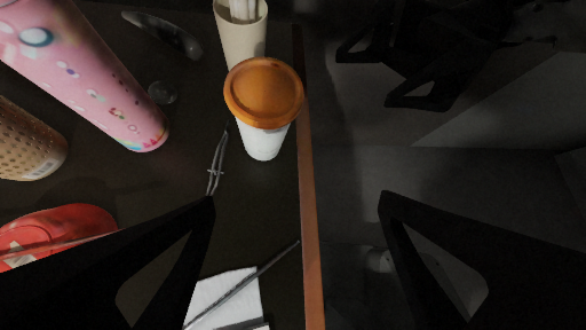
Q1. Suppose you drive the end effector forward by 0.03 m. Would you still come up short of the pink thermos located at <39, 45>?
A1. Yes

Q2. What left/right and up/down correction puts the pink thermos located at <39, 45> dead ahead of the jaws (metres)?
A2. 0.171 m left, 0.077 m up

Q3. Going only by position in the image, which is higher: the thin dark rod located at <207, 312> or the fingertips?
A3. The fingertips

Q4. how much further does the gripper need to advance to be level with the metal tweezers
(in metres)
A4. 0.188 m

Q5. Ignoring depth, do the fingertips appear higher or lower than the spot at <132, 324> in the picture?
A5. Higher

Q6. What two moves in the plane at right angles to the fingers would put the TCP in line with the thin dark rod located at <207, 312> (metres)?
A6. 0.098 m left, 0.185 m down

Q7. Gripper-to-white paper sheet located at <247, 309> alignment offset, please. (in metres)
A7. 0.055 m left, 0.195 m down

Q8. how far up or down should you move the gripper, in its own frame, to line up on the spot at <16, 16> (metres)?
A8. 0.091 m up

